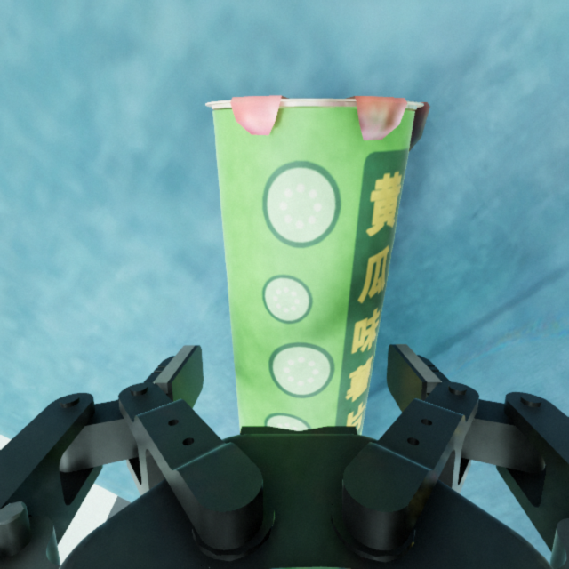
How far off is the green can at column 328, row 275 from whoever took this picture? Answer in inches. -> 3.8in
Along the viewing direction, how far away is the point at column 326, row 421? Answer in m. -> 0.128m
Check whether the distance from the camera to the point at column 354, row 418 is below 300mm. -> Yes
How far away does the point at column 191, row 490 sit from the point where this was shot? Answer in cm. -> 5.6cm
